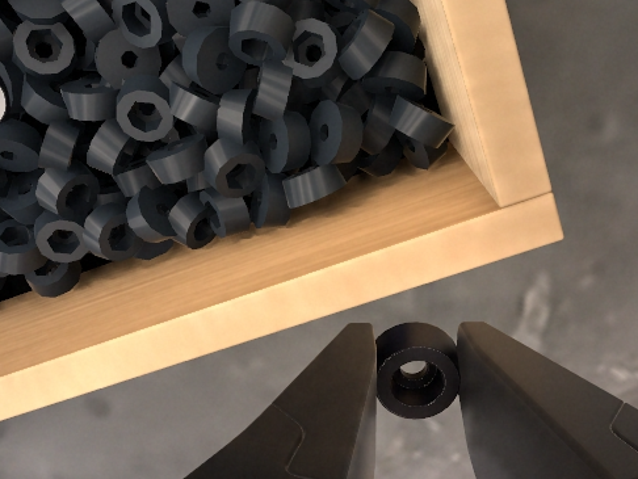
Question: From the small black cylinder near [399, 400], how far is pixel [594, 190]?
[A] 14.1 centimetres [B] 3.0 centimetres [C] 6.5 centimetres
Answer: A

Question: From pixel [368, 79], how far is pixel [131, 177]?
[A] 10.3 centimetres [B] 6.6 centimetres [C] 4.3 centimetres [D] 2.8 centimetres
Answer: B

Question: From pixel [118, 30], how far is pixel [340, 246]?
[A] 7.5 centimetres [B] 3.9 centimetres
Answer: A

